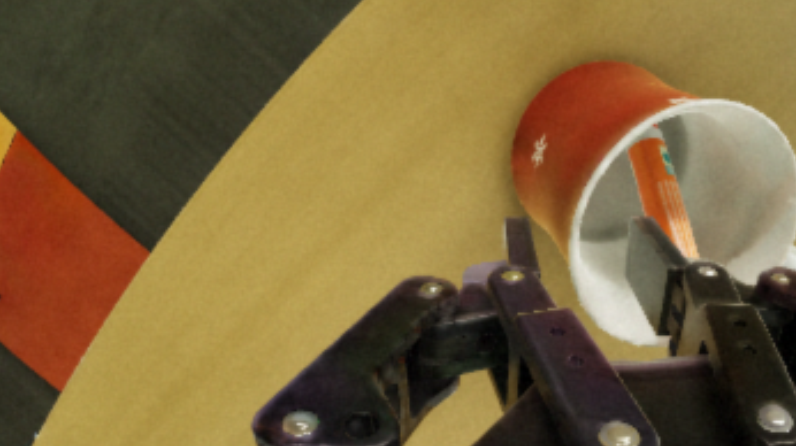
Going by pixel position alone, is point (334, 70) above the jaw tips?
Yes.
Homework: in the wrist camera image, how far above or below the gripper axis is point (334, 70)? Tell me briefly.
Approximately 4.7cm up.
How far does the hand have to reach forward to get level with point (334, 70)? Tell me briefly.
About 7.6cm, forward only.
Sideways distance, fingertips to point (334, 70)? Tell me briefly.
For point (334, 70): 9.3cm to the left.
